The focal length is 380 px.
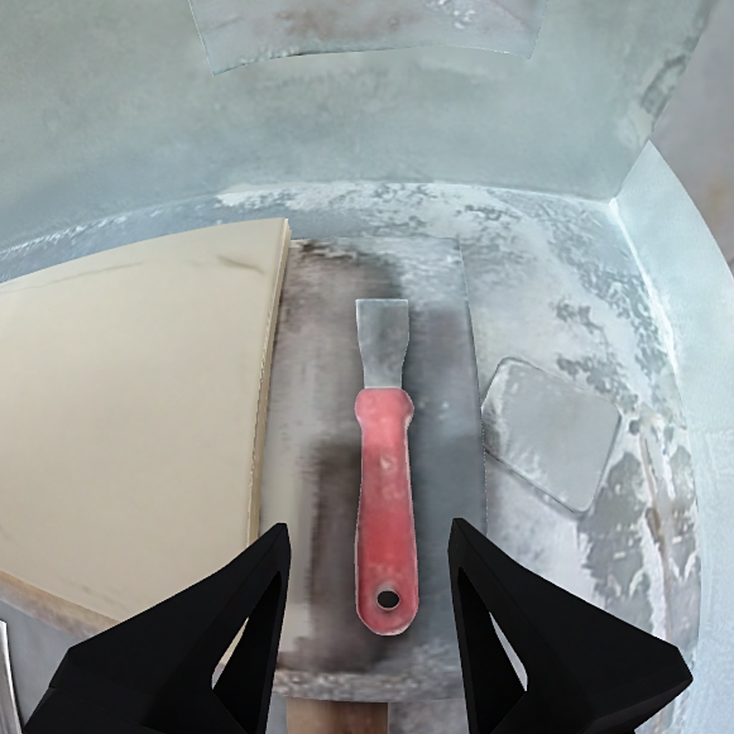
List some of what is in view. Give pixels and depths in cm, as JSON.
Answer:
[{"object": "red handled scraper", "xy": [387, 470], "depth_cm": 17.4}, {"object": "long cream slab", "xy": [286, 236], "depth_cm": 23.2}, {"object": "small square scraper plate", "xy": [546, 409], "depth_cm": 22.8}, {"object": "steel cleaver", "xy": [4, 624], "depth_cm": 15.8}]

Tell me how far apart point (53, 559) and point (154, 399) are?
0.118 meters

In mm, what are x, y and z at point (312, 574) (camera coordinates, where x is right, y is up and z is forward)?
(-26, -98, 161)

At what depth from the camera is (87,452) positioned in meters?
0.171

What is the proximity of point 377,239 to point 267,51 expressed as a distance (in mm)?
138

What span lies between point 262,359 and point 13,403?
0.196 metres

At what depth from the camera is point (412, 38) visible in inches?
6.21

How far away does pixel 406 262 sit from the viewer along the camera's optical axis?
23.1 centimetres

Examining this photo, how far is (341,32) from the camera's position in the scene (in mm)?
154

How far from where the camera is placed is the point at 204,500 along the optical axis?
0.528ft

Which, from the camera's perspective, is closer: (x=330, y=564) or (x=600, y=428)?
(x=330, y=564)

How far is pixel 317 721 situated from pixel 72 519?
170 millimetres

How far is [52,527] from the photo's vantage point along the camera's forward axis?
15.3 centimetres

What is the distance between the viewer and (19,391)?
0.623 feet

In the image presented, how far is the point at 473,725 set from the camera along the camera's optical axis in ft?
0.204

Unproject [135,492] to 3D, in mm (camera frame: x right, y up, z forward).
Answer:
(-117, -63, 162)

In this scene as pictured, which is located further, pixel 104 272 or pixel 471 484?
pixel 104 272
